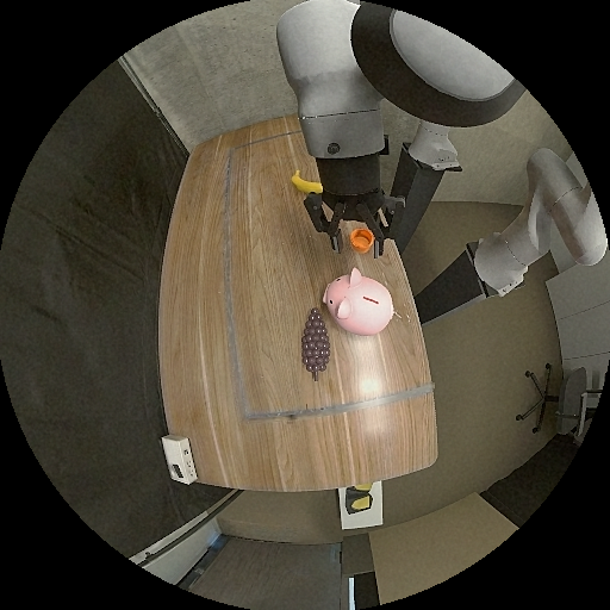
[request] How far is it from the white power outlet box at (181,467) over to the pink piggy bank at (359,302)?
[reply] About 62.1 cm.
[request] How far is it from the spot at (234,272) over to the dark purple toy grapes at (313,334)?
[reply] About 29.1 cm.
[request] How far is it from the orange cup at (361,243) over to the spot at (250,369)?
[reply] About 42.5 cm.
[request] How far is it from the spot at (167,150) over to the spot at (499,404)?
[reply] About 262.0 cm.
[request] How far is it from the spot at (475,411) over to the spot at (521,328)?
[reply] About 82.2 cm.
